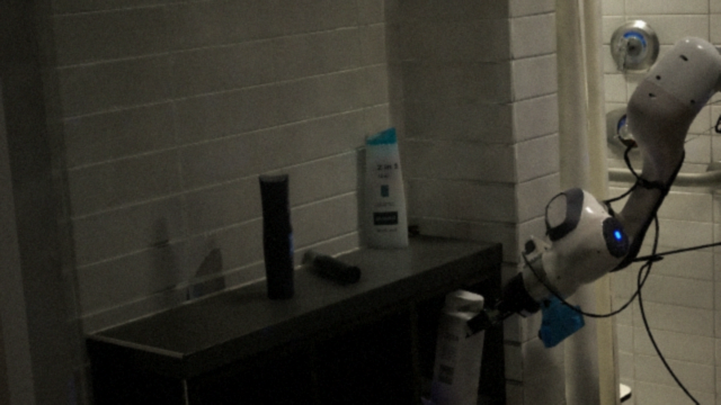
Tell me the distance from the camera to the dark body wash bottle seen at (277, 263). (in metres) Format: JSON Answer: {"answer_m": 2.15}
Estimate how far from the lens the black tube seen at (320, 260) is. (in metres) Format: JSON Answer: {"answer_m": 2.33}
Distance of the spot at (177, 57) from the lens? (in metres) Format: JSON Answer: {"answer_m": 2.13}
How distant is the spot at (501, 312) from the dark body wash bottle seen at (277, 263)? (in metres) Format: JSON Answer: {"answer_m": 0.43}
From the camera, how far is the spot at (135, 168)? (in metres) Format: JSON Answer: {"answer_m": 2.08}
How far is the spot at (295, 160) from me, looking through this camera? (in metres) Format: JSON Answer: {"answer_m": 2.35}
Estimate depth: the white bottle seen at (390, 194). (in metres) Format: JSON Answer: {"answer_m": 2.47}
